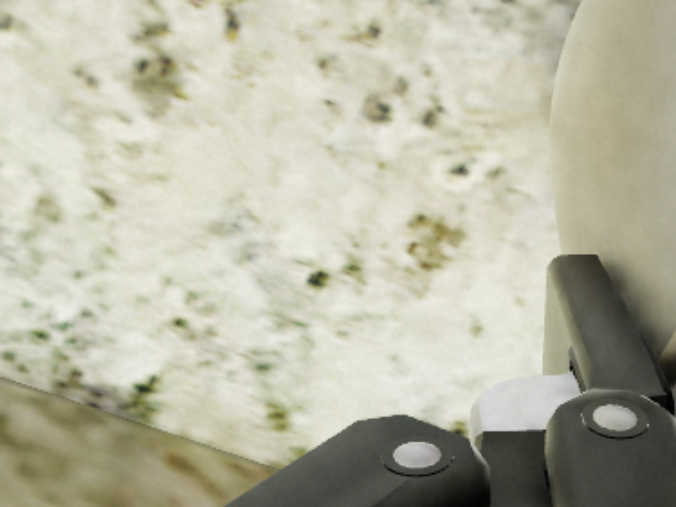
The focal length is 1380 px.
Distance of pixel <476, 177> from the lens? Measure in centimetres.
Maybe 25.9 cm.
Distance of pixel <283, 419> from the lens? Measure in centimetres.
Maybe 29.2 cm.
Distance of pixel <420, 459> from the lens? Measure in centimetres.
Maybe 11.5 cm.
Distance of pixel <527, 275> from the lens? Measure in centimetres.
Maybe 27.0 cm.
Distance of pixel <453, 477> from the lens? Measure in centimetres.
Maybe 11.3 cm.
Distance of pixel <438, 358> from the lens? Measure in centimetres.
Maybe 28.2 cm.
